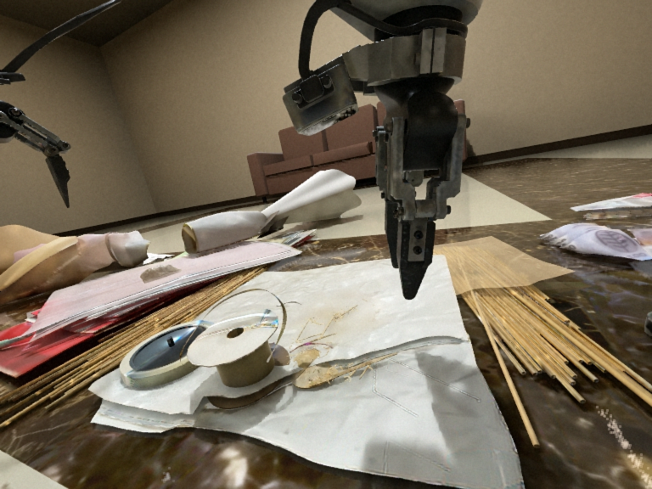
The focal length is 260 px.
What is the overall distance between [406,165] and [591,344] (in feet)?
0.670

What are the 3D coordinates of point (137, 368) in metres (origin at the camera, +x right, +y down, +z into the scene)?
(-0.179, 0.118, 0.248)

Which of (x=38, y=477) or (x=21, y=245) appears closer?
(x=38, y=477)

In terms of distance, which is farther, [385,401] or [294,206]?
[294,206]

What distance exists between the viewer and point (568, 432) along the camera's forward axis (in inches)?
5.86

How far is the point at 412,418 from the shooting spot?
0.169m

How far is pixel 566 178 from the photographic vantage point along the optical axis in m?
0.961

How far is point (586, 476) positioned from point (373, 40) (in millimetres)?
271

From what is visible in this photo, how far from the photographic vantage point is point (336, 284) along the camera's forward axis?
39.6cm

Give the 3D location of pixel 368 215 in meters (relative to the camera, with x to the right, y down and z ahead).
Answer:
(0.160, -0.109, 0.977)

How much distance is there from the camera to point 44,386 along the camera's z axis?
287 mm

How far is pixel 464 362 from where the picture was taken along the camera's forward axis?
0.671 ft

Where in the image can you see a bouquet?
[319,192]

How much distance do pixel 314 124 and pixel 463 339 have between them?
210mm

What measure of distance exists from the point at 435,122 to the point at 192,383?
0.274 meters

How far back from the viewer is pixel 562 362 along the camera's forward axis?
0.188 meters

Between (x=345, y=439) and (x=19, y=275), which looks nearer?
(x=345, y=439)

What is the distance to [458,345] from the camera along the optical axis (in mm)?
222
